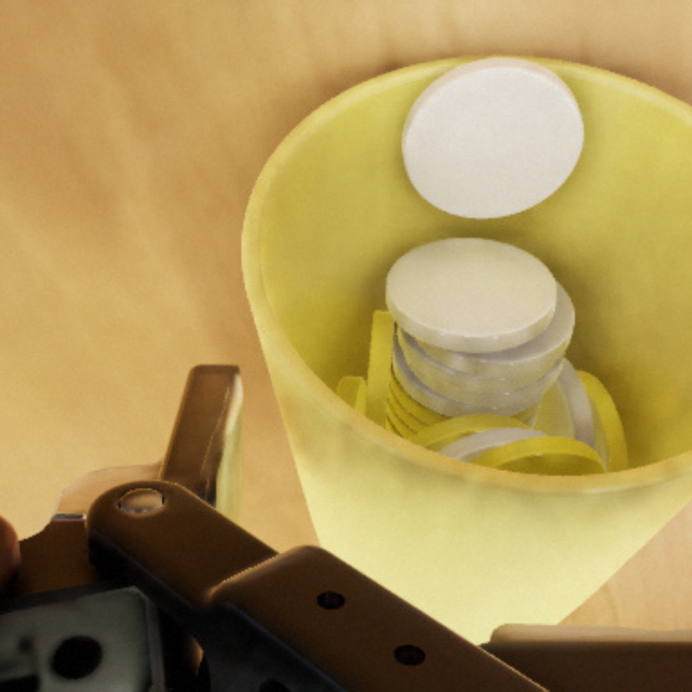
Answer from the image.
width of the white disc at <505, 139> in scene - 2.9cm
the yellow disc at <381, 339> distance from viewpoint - 18.0cm
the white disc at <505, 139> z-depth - 16.8cm
